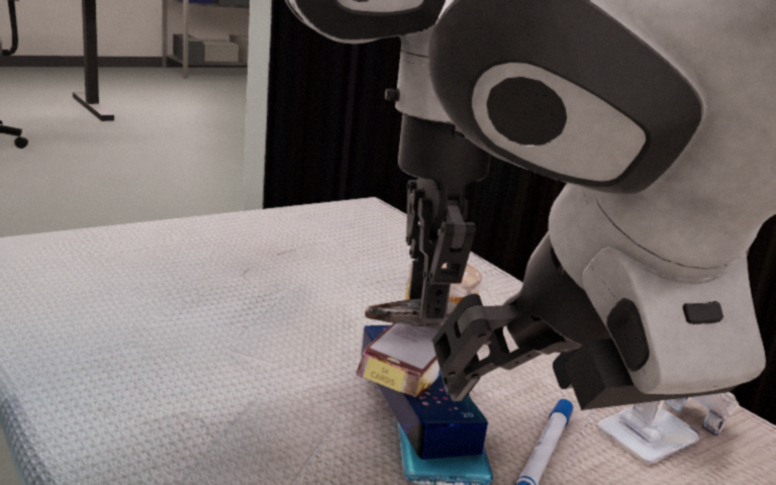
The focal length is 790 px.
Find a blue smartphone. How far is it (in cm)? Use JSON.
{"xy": [418, 472], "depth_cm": 60.3}
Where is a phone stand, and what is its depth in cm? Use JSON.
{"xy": [645, 443], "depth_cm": 67.5}
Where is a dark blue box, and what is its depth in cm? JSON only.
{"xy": [456, 433], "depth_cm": 61.4}
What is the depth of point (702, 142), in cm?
31.0
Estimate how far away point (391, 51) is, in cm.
119.7
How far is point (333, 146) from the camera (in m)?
1.287
